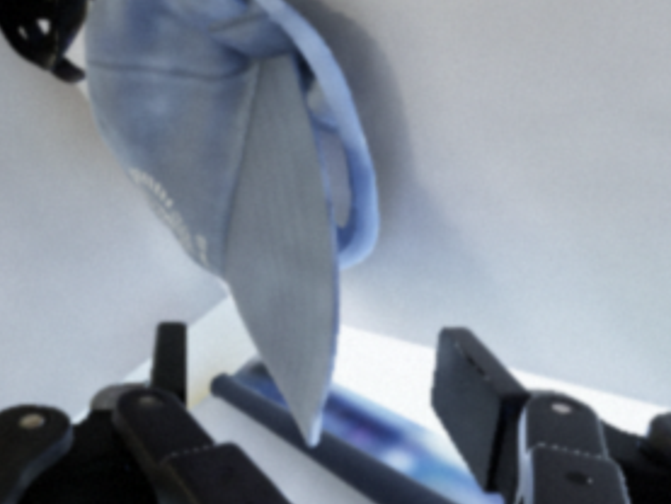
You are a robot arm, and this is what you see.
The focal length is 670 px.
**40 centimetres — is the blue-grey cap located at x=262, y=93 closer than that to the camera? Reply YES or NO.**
YES

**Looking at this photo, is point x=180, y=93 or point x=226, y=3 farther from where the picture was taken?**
point x=180, y=93

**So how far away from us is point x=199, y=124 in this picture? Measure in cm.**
26.6

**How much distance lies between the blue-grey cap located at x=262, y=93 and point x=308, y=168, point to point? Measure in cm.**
4.1

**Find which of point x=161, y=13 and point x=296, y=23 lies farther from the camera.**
point x=161, y=13

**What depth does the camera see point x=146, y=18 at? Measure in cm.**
25.6

